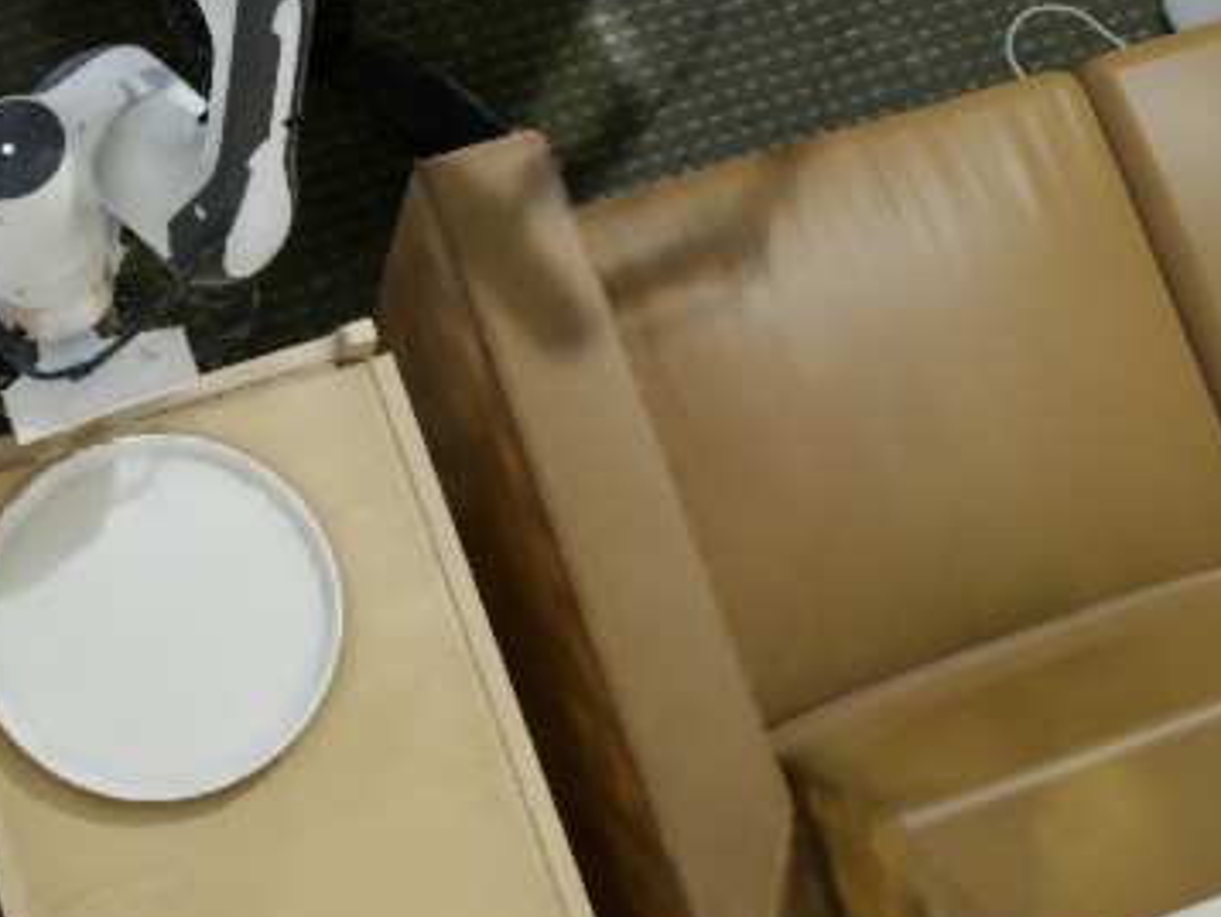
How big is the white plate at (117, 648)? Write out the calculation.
True size ≈ 26.5 cm
Opposite edges: (22, 749), (285, 485)
Size in the image = √((285 - 22)² + (749 - 485)²) = 373 px
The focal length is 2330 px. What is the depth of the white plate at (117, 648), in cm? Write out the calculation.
Depth = focal length · true size / size in the image = 2330 · 26.5 / 373 = 165.5 cm
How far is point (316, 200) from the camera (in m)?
2.552
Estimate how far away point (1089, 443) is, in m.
2.075
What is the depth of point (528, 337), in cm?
179.8
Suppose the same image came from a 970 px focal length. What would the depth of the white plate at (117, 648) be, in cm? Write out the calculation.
Depth = focal length · true size / size in the image = 970 · 26.5 / 373 = 68.9 cm
